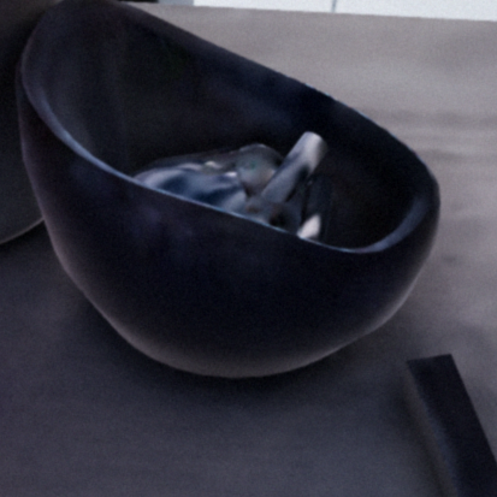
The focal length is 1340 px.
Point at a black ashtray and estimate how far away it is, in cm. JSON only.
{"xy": [113, 143], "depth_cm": 32.3}
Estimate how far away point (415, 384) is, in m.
0.288
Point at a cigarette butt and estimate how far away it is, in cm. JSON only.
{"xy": [314, 191], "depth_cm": 32.1}
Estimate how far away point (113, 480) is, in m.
0.280
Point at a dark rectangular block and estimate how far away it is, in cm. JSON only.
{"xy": [459, 433], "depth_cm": 27.8}
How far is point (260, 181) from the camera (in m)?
0.324
